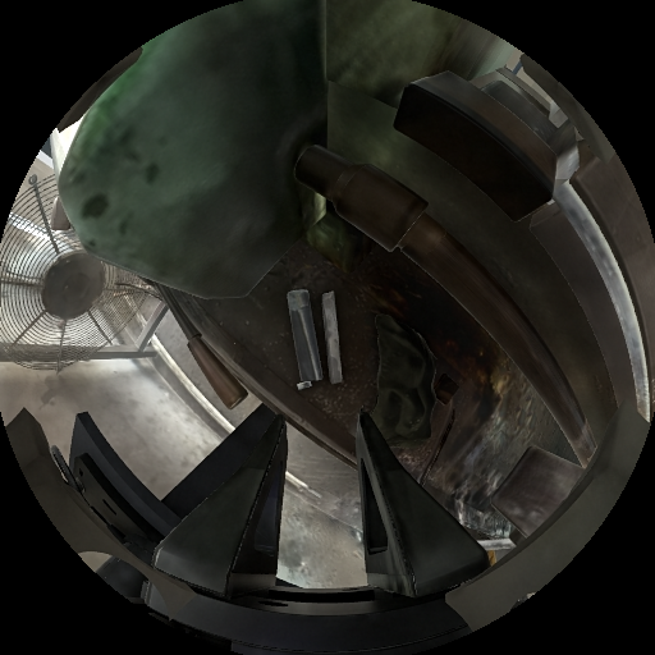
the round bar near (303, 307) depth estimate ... 8.9 inches
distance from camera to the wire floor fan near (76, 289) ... 14.5 inches
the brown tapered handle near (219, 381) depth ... 4.7 inches
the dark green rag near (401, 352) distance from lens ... 8.5 inches
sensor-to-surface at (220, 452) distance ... 9.0 inches
